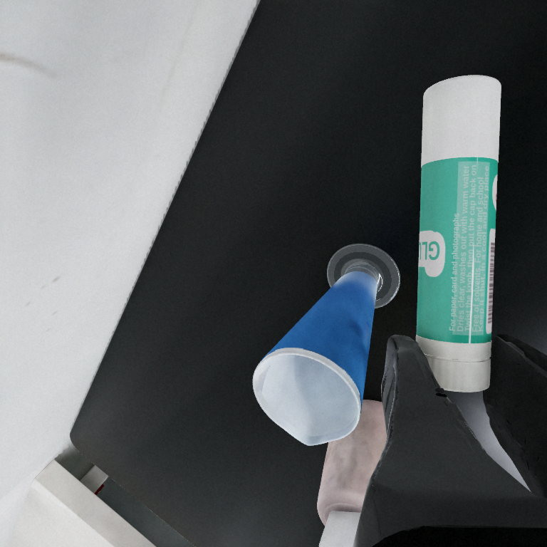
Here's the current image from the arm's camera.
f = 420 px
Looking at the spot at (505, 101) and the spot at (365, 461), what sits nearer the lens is the spot at (505, 101).
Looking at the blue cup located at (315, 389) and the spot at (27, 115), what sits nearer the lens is the spot at (27, 115).
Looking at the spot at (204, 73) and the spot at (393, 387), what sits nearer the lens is the spot at (393, 387).
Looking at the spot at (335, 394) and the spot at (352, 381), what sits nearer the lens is the spot at (352, 381).
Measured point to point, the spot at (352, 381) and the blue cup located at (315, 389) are 46mm apart.
